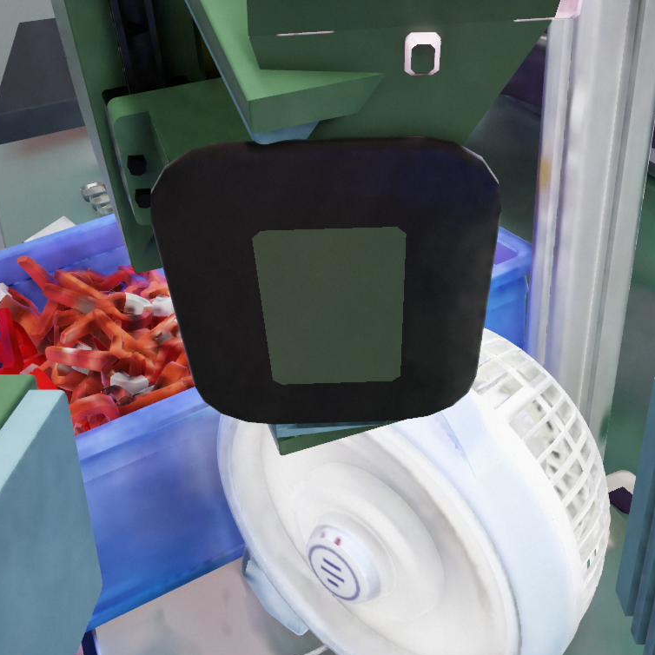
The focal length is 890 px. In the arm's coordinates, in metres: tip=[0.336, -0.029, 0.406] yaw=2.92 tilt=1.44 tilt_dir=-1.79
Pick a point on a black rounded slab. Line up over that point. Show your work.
Black rounded slab: at (324, 328)
Spot straight below the gripper: below the image
Offset right in the image ≈ -0.004 m
Offset up in the image ≈ 0.027 m
Image right, in the arm's axes = (cos(yaw), sin(yaw)) = (cos(2.92), sin(2.92)) = (-0.976, 0.220)
Image up, in the arm's axes = (-sin(yaw), cos(yaw)) = (-0.220, -0.976)
Move = offset right · image right + offset up · image up = -0.004 · (-0.976, 0.220) + 0.027 · (-0.220, -0.976) = (-0.002, -0.027) m
Goal = tip + move = (0.336, -0.029) + (-0.002, -0.027) = (0.334, -0.056) m
Distance to move = √((-0.002)² + (-0.027)²) = 0.027 m
Already lined up (within 0.02 m)? 0.027 ≥ 0.02, so no
